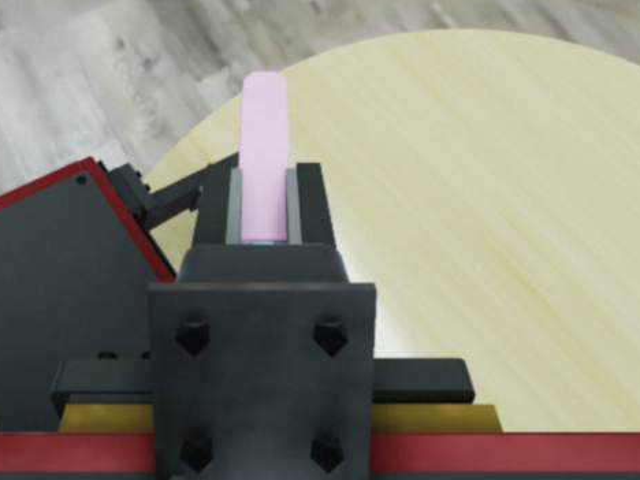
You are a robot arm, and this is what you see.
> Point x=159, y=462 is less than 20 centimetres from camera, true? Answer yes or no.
Yes
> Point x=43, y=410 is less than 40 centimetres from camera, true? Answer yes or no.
Yes
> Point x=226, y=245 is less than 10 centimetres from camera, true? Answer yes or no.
Yes
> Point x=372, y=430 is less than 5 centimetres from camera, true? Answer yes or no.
No
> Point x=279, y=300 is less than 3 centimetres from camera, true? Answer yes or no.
No
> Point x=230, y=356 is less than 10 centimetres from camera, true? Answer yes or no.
Yes
